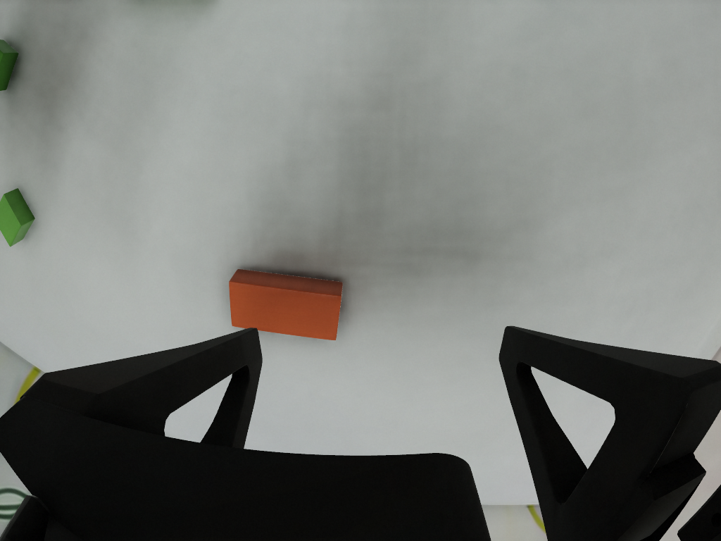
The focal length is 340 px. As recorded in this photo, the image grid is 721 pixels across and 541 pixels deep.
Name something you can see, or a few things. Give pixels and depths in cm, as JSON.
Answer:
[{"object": "orange block", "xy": [274, 301], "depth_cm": 17.0}, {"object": "small green block", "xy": [18, 216], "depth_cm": 14.7}]

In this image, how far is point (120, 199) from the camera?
0.523 feet

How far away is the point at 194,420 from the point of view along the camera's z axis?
0.24m

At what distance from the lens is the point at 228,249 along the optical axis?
174 millimetres

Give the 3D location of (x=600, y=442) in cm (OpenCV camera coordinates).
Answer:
(25.3, 18.1, 27.0)

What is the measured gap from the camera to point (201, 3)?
11.7cm

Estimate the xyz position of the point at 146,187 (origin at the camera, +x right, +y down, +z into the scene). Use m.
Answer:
(-0.115, -0.045, 0.157)

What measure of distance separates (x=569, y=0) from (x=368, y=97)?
0.12 meters

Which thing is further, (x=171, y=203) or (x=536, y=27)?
(x=171, y=203)

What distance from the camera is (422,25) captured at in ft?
0.41

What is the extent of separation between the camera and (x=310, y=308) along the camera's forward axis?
172mm

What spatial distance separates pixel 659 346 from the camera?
0.695 feet

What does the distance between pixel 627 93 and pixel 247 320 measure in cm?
24.4

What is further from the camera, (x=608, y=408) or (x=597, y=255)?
(x=608, y=408)

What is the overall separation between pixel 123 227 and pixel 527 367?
21.2cm

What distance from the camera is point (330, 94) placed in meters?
0.14

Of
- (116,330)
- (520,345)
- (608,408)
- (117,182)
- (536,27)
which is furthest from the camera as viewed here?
(608,408)

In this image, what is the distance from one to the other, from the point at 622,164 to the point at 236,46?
210mm
